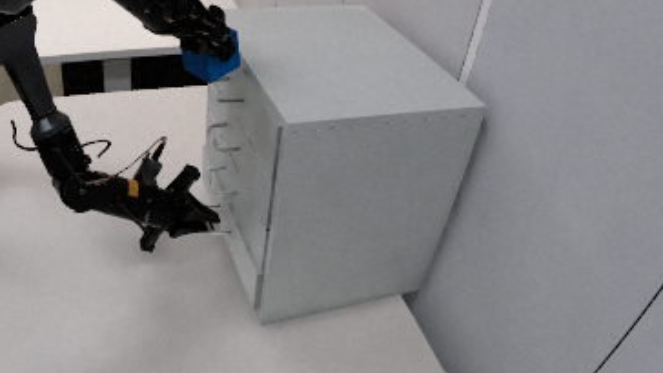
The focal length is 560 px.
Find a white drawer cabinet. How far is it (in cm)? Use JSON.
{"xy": [343, 221], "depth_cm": 68.5}
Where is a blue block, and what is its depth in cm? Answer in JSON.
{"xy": [197, 62], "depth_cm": 61.3}
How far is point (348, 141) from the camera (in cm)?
60.9
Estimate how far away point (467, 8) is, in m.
0.685
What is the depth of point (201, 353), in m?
0.719
